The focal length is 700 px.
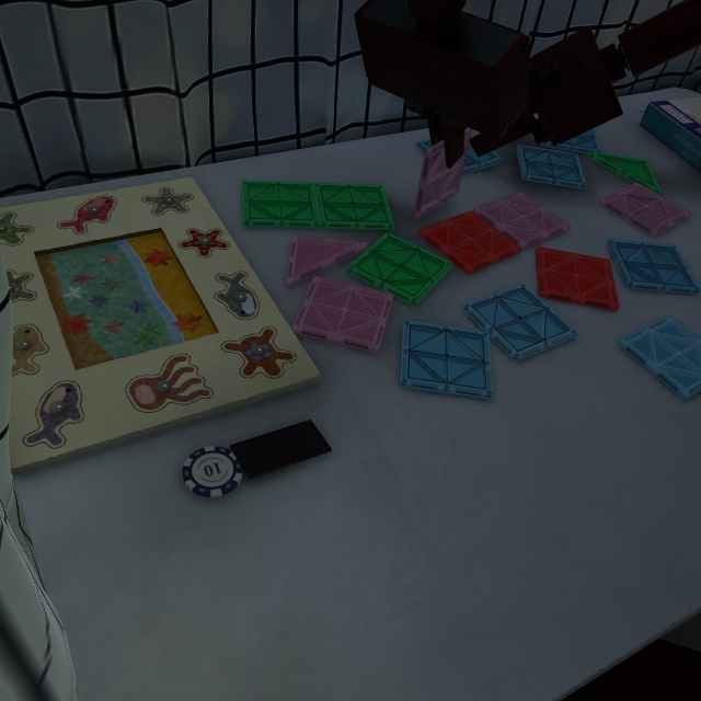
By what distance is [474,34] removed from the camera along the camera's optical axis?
54.3 centimetres

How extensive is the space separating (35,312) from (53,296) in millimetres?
27

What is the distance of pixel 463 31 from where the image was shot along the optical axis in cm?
54.7

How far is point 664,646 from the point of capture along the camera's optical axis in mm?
952

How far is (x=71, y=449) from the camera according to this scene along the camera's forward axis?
1.520 feet

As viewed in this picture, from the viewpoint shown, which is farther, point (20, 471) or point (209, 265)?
point (209, 265)

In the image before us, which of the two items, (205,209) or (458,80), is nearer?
(458,80)

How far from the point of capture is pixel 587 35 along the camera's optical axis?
0.761 m

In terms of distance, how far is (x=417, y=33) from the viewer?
1.814 feet

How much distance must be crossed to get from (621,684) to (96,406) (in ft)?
2.570

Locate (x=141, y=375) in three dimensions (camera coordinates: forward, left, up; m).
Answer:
(0.516, 0.154, -0.018)

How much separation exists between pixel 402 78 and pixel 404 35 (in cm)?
4.8

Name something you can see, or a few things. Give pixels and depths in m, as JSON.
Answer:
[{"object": "pink square tile", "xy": [438, 183], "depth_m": 0.695}, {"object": "blue square tile", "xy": [647, 269], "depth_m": 0.693}, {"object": "blue white poker chip", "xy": [213, 474], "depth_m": 0.468}, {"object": "wooden animal puzzle board", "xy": [107, 322], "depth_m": 0.557}]

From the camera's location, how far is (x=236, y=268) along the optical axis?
24.23 inches

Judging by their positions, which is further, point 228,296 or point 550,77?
point 550,77

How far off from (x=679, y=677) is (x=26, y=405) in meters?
0.886

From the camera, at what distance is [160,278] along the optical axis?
60.2 cm

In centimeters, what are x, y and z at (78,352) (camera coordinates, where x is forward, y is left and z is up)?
(53.2, 20.7, -0.1)
